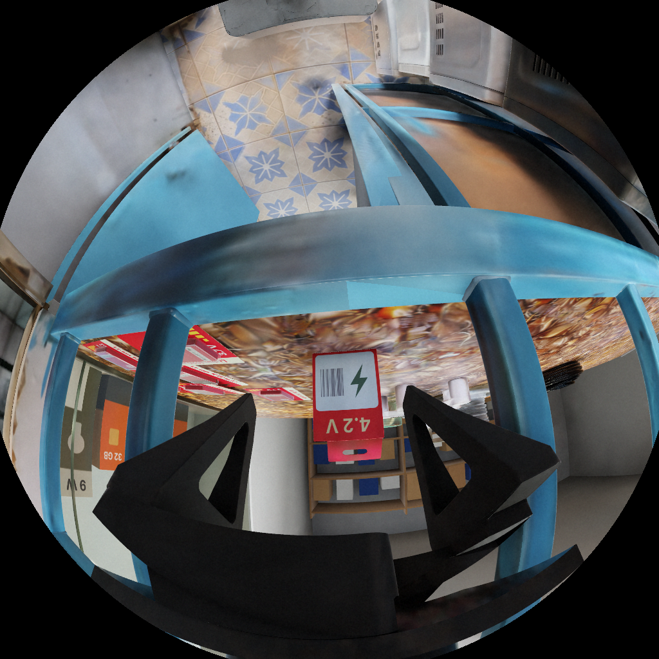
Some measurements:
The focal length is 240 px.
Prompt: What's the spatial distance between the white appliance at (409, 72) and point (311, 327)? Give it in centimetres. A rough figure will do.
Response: 78

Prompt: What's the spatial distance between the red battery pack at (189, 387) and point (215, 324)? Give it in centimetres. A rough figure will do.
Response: 19

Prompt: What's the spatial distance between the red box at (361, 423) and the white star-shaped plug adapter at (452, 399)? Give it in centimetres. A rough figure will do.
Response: 23

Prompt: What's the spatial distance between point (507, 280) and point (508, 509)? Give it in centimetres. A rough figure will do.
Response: 10

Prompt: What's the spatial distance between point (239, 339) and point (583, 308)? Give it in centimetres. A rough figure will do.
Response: 33

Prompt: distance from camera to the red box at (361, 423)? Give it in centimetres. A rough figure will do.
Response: 17

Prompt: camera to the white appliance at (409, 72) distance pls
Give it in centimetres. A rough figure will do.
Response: 35

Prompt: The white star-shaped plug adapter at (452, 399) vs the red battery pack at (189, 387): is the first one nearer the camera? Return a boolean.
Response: false

